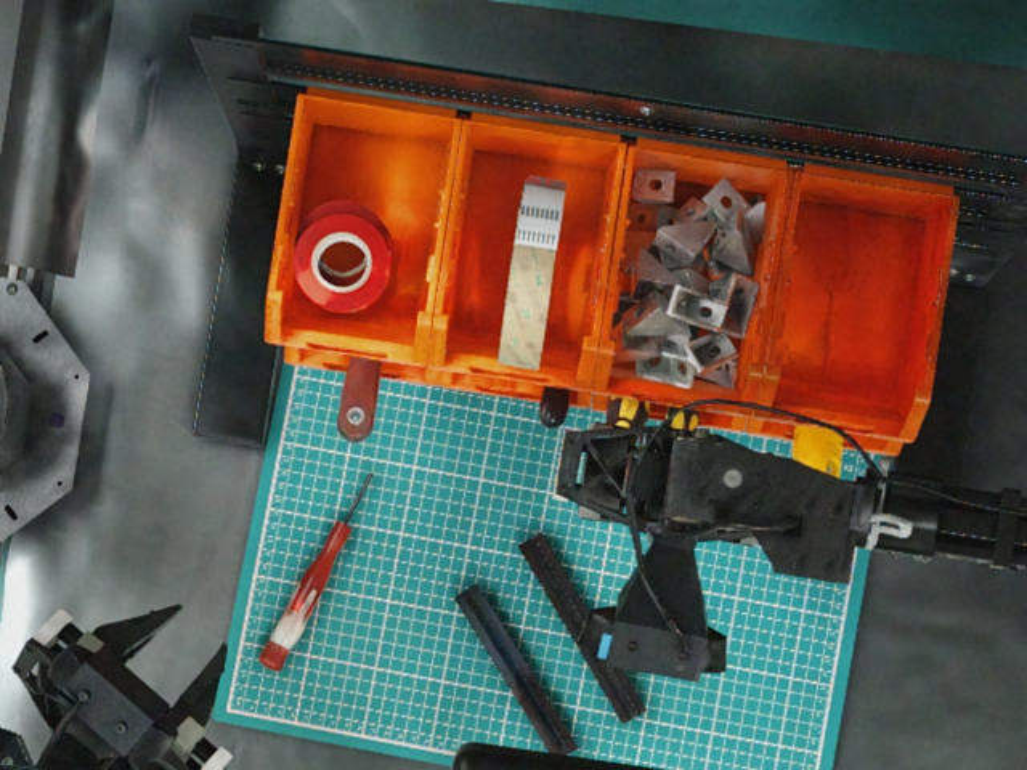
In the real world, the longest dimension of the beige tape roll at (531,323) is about 0.12 meters.
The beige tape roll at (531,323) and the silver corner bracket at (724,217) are 0.17 meters apart.
